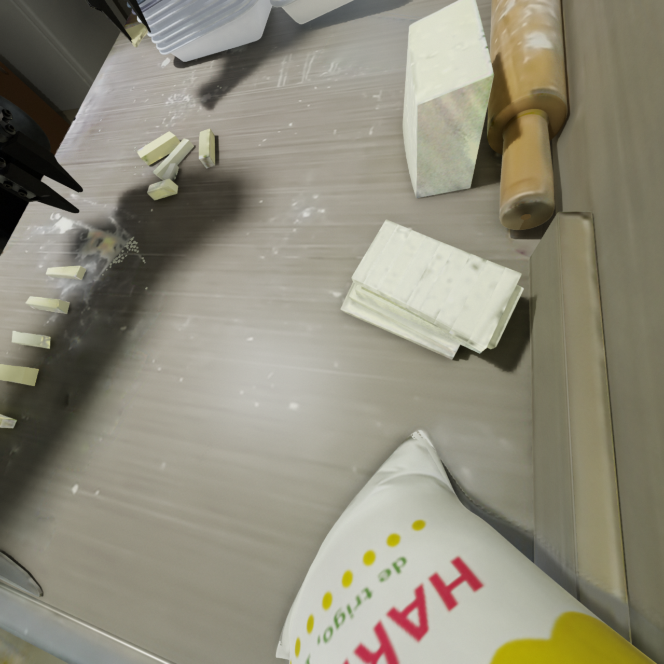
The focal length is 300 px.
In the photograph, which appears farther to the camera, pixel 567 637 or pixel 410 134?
pixel 410 134

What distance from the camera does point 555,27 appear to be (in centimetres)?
22.5

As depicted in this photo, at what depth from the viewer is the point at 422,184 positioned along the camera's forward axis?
24.8cm

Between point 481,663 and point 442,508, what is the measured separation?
0.07m

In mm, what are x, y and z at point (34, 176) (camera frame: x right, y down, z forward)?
(-546, -286, 557)

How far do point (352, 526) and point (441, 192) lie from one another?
253 millimetres

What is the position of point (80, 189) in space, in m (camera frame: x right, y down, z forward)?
(-0.261, -0.148, 0.315)

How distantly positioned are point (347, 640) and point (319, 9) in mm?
553

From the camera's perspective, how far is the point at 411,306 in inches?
7.43

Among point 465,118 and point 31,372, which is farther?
point 31,372

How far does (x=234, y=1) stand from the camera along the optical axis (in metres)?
0.34

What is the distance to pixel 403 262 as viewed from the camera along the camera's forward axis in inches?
7.84

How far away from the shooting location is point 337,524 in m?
0.17

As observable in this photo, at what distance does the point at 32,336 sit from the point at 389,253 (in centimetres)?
35.7

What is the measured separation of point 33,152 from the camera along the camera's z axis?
272 millimetres

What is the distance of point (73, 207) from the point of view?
30.2 centimetres
